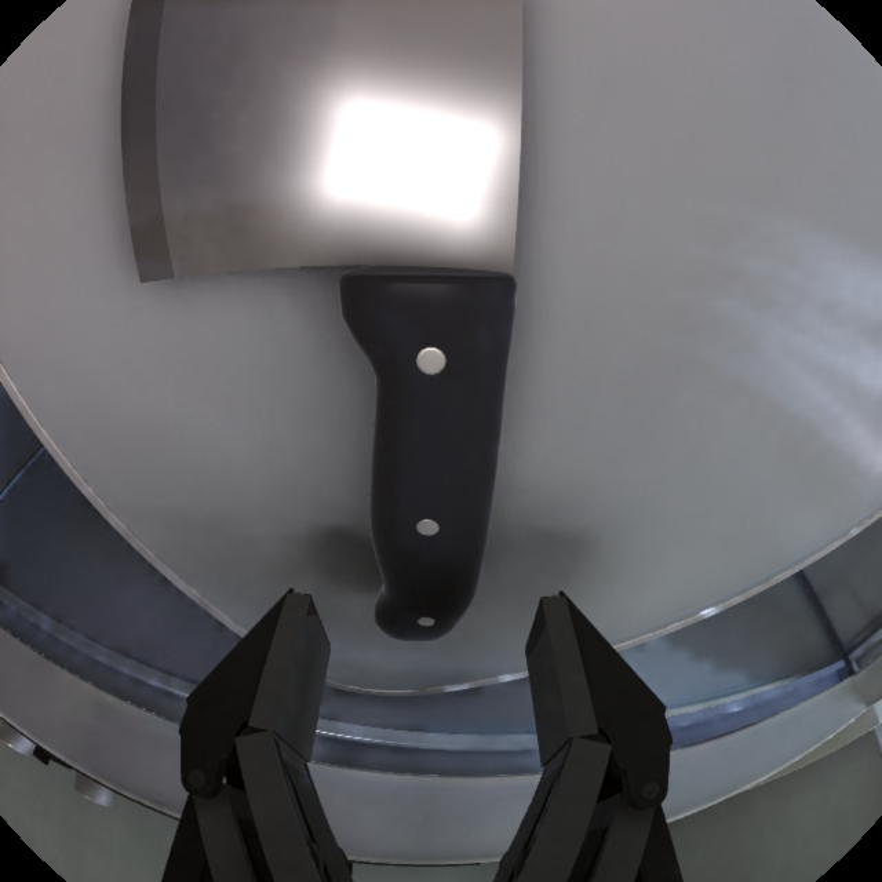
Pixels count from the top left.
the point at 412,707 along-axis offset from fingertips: 33mm
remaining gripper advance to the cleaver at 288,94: 11mm
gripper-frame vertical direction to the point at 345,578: down
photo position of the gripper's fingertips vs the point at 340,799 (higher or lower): higher
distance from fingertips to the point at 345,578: 47mm
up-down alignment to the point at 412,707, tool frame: 158mm down
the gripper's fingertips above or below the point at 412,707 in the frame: above
